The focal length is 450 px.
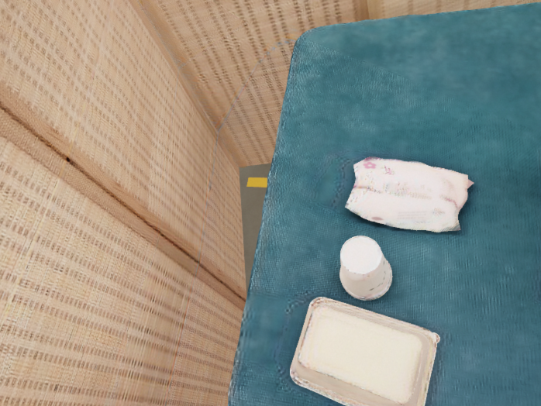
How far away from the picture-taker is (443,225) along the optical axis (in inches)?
25.67

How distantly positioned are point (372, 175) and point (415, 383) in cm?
29.5

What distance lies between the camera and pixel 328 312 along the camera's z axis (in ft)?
1.97

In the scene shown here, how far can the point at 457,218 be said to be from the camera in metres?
0.65

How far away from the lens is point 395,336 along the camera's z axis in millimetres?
568

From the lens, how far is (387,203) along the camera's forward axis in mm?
666

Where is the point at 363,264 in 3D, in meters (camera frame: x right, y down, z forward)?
(0.118, 0.078, 0.582)

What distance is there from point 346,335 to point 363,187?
0.22 m

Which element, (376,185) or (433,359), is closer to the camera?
(433,359)

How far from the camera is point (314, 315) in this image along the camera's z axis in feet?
1.98

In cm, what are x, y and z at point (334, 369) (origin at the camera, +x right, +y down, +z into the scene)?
(8.0, 20.8, 56.8)

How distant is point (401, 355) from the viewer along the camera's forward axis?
558 mm

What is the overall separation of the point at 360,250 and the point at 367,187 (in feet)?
0.42

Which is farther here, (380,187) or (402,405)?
(380,187)

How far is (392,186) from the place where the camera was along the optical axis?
67.0cm

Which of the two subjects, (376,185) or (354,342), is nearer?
(354,342)

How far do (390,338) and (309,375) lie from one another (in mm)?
116
